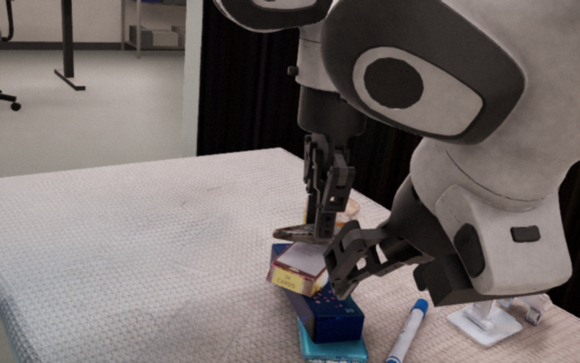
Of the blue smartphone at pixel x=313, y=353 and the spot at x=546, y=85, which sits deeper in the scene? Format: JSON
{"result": "blue smartphone at pixel x=313, y=353"}
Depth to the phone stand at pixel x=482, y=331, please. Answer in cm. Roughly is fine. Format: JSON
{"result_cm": 68}
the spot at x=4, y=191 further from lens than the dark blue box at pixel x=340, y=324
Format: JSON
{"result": true}
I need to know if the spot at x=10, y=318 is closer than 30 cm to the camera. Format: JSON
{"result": false}
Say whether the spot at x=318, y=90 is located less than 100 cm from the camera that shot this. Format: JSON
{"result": true}
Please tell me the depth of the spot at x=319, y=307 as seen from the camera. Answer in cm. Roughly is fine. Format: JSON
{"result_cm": 62}
